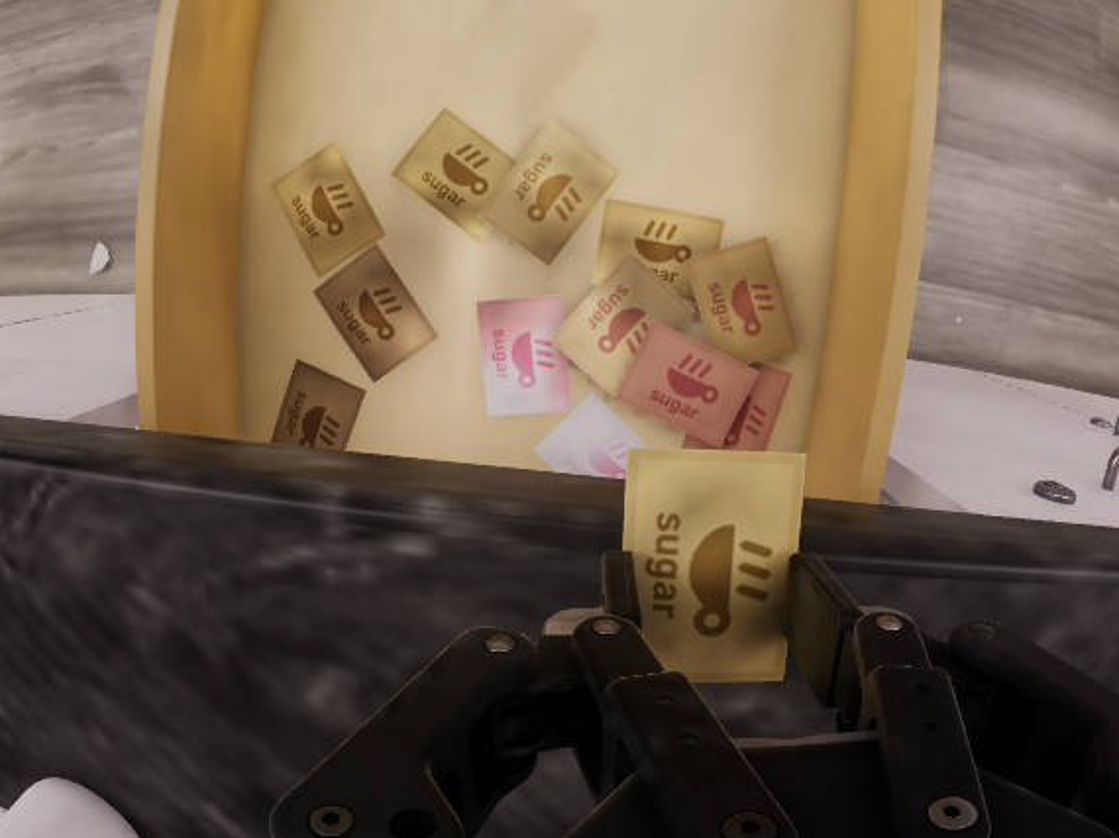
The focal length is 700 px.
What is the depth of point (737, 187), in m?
0.320
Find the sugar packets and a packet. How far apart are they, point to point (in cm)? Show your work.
Sugar packets: pixel (739, 295), depth ≈ 32.8 cm
Packet: pixel (695, 232), depth ≈ 32.4 cm
Gap across the image ≈ 3.7 cm
Depth gap = 32.8 - 32.4 = 0.4 cm
Straight-line distance = √(gap across the image² + depth gap²) = √(3.7² + 0.4²) = 3.7 cm
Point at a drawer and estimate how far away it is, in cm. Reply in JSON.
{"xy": [729, 53], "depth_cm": 29.9}
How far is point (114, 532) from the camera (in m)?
0.210
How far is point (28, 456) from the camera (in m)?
0.205
